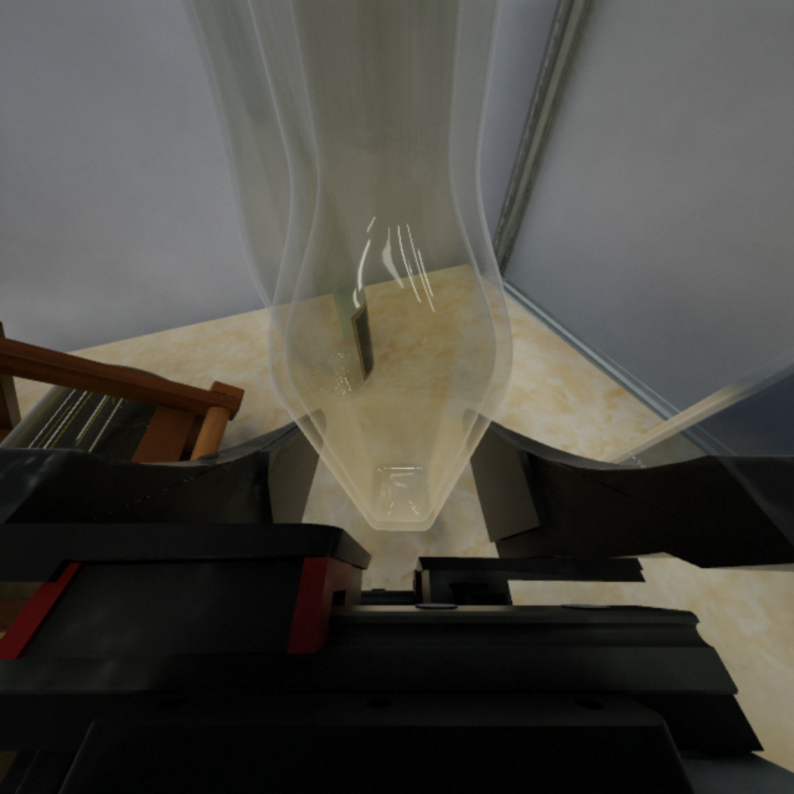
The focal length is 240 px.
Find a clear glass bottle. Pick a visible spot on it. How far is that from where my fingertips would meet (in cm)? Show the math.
Where the fingertips would meet: at (394, 405), depth ≈ 14.3 cm
Clear glass bottle: at (379, 278), depth ≈ 3.6 cm
Forward = object depth - fingertip depth = 3.6 - 14.3 = -10.7 cm
Right of the fingertips ≈ -0.1 cm
Down from the fingertips ≈ -2.3 cm
Distance = √(forward² + right² + down²) = √((-10.7)² + (-0.1)² + (-2.3)²) = 10.9 cm
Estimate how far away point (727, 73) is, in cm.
21.3
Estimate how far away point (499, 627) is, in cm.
2.9
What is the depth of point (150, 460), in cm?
13.9
